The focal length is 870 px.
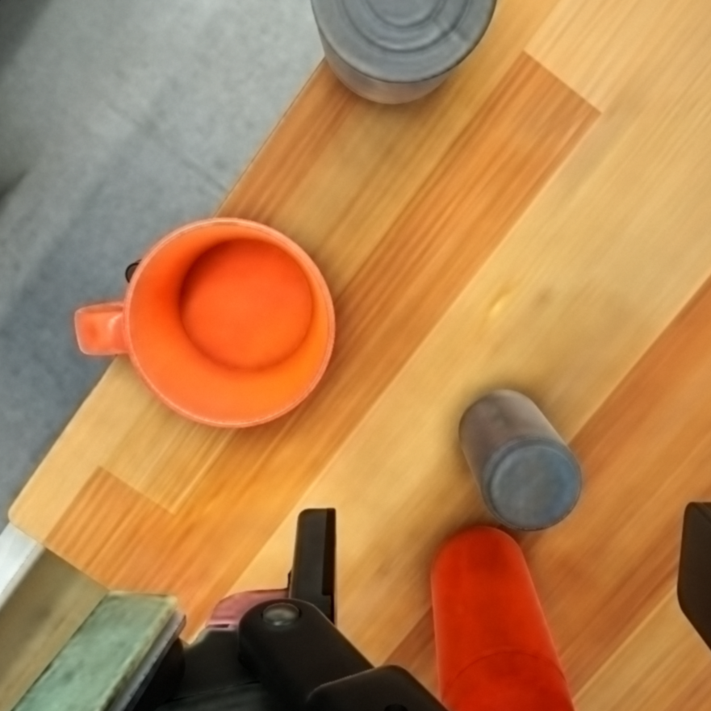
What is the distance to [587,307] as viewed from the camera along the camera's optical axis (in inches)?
10.97

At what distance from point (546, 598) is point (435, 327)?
0.103 meters

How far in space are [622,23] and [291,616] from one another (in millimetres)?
218

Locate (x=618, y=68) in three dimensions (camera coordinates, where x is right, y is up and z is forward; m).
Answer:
(0.079, 0.087, 0.264)

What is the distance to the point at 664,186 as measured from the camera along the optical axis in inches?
10.67

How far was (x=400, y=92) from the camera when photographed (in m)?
0.229

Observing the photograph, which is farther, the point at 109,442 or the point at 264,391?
the point at 109,442

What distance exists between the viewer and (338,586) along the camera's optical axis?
0.298 m

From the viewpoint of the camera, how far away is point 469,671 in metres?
0.216

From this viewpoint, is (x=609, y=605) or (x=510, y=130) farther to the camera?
(x=609, y=605)

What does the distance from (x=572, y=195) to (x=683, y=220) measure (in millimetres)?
36

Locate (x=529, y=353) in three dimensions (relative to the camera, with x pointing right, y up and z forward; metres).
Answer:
(0.057, 0.001, 0.282)

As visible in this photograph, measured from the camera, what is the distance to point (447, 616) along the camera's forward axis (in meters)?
0.249

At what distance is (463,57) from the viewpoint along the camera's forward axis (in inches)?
8.04

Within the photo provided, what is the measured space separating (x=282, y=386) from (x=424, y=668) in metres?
0.120

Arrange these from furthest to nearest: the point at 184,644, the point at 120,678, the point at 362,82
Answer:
1. the point at 184,644
2. the point at 362,82
3. the point at 120,678

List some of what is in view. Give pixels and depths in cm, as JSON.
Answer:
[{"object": "orange cup", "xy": [184, 306], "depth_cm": 27.5}, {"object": "small grey cylinder", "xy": [537, 464], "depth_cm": 23.0}]

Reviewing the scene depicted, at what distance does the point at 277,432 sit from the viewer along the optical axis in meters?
0.287
